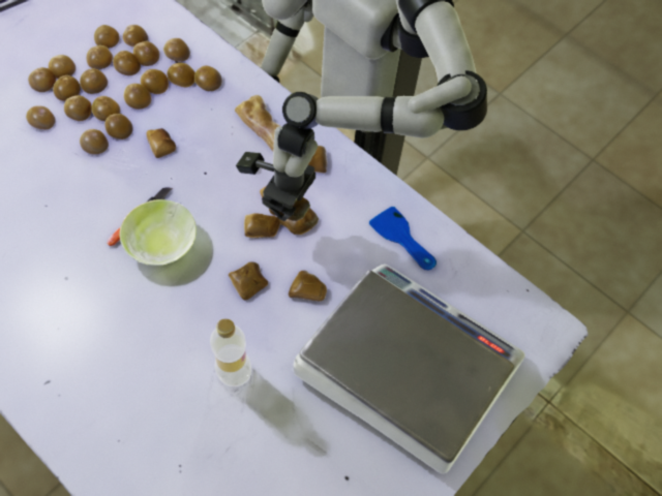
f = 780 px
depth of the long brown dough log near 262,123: 1.82 metres
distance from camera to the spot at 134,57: 1.91 metres
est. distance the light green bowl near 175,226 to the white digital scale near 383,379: 0.58 metres
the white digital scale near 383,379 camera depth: 1.45 metres
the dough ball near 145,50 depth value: 1.92 metres
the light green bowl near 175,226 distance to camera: 1.70 metres
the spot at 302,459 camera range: 1.48 metres
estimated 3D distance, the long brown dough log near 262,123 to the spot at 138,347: 0.60 metres
